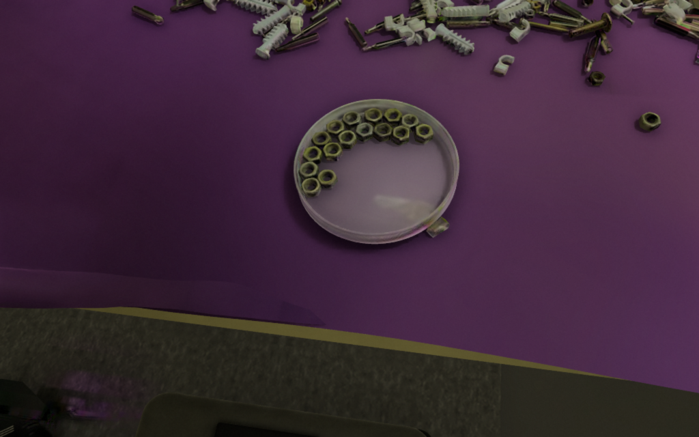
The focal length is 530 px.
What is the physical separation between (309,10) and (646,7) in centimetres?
22.3

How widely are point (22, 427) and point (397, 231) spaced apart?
1.033m

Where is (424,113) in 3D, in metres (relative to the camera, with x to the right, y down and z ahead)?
(0.043, -0.060, 0.305)

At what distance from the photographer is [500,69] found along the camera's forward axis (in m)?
0.330

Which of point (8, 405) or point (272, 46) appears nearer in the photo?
point (272, 46)

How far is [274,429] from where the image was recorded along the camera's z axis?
2.702 feet

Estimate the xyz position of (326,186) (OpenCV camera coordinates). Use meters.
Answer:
(-0.013, -0.017, 0.293)

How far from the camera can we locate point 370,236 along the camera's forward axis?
0.270 m

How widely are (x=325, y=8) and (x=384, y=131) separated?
0.111m

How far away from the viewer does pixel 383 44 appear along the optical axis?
34.6cm

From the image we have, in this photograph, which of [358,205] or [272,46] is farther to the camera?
[272,46]

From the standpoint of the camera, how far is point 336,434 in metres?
0.817

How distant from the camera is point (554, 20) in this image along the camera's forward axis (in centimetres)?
35.2

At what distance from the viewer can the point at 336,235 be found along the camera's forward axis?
0.281 metres

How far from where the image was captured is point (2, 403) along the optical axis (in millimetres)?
1015

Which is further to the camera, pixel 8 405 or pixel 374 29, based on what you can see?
pixel 8 405

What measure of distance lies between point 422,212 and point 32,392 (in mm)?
1036
